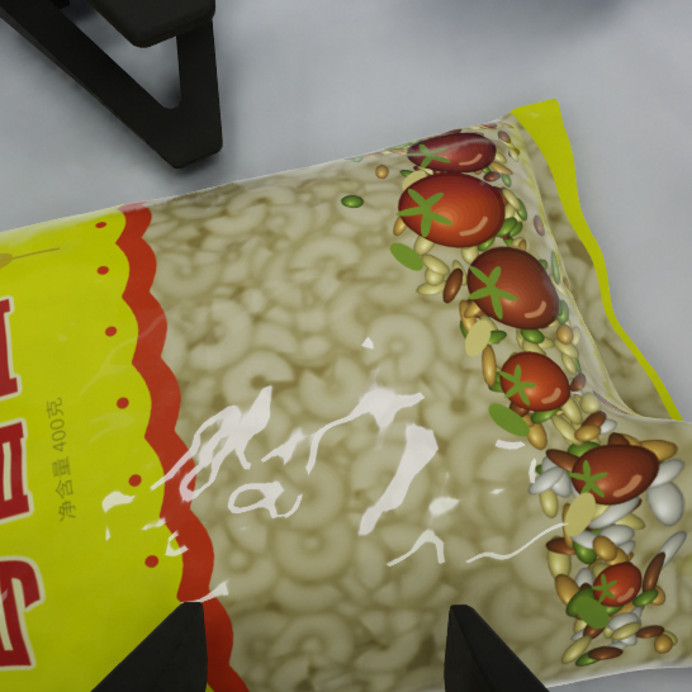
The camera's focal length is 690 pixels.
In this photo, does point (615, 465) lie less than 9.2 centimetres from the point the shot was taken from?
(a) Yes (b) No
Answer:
b
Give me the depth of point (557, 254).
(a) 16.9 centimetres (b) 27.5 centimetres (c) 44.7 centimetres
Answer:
a
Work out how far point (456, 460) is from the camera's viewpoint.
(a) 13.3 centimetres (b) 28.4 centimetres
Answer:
a
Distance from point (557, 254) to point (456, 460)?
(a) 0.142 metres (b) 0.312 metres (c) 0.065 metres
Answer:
c
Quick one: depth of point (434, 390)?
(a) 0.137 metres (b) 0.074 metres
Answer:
a
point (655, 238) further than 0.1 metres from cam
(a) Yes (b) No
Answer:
a
